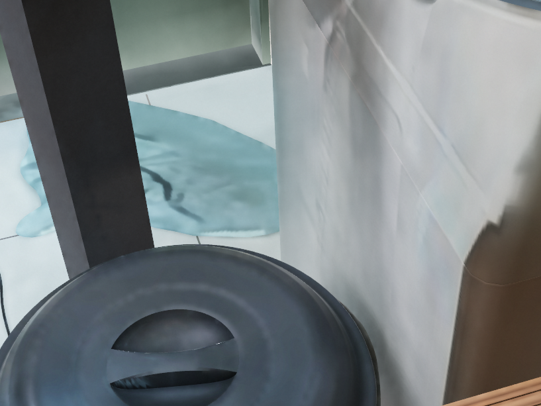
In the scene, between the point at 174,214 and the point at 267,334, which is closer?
the point at 267,334

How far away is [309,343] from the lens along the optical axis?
1086 millimetres

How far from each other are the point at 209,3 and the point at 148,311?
143.8 centimetres

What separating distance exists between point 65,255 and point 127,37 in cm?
96.8

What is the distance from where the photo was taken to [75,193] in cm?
139.4

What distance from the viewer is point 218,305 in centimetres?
113.7

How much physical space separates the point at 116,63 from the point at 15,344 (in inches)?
15.92

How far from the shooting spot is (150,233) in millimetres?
1539

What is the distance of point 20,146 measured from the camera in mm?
2290

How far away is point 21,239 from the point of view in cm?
207.0

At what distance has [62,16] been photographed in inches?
47.93

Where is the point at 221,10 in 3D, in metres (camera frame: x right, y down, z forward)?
(-0.123, -0.482, 2.455)

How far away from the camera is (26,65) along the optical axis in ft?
4.184

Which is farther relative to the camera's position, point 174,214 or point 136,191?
point 174,214

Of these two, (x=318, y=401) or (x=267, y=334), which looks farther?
(x=267, y=334)

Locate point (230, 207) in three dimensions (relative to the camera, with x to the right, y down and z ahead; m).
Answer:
(-0.085, 0.010, 2.087)

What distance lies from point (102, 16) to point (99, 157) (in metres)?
0.218
